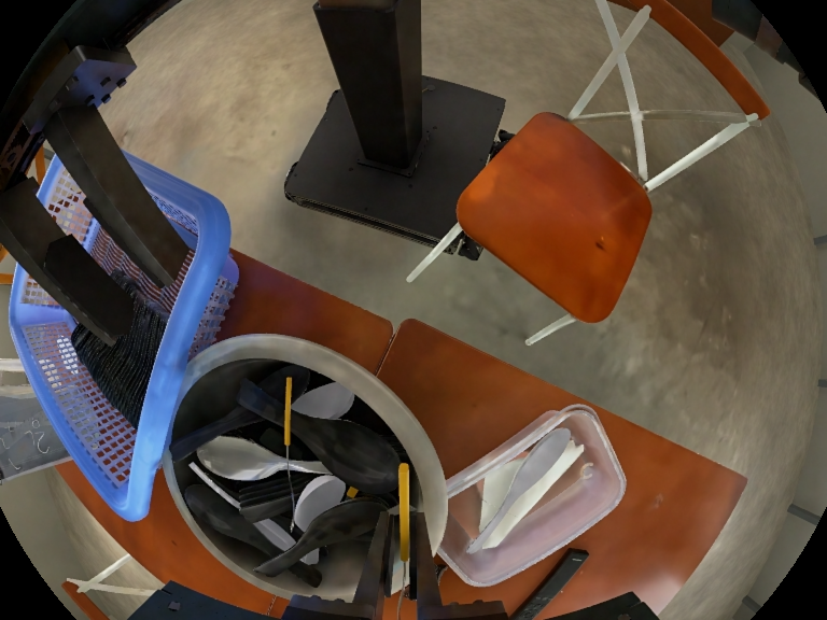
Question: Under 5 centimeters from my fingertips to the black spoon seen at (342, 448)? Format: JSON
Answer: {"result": false}

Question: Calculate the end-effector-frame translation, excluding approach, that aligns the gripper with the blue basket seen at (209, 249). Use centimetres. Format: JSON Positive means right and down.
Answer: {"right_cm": -13.6, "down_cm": -15.9}

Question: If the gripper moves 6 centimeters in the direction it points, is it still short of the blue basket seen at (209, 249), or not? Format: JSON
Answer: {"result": false}

